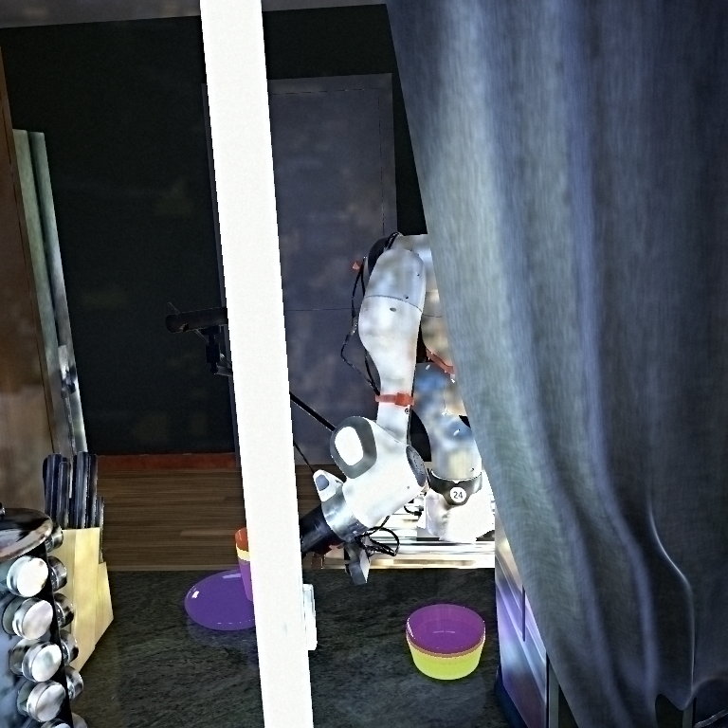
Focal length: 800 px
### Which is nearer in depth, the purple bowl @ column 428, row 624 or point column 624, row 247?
point column 624, row 247

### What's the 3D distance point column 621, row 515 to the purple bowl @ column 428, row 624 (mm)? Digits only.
508

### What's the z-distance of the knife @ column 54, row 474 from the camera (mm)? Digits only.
1265

